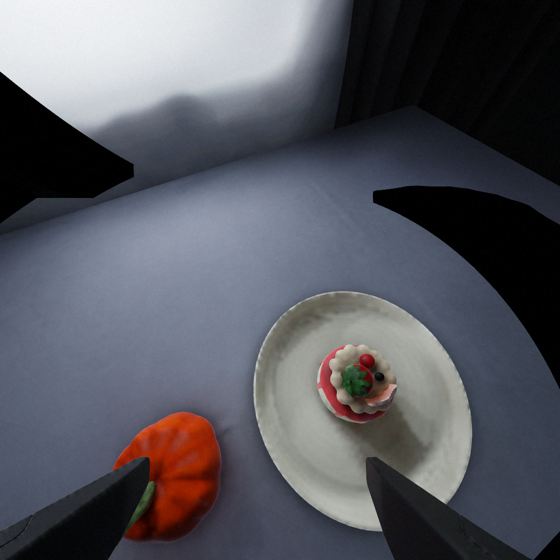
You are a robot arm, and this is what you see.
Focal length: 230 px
Estimate how far from the lens the spot at (x=262, y=331) is. No need to be exact.
Answer:
0.27 m
Looking at this photo, what's the depth of the spot at (x=91, y=297)? No need to be exact.
Answer:
0.30 m
From the camera, how far is the spot at (x=96, y=400)? No need to be exact.
Answer:
0.23 m
How far away from the viewer does the cake at (x=346, y=379) sit? No need to be exact.
Answer:
0.18 m
Need the closer of the spot at (x=430, y=309) and the spot at (x=72, y=474) to the camera.
Answer:
the spot at (x=72, y=474)
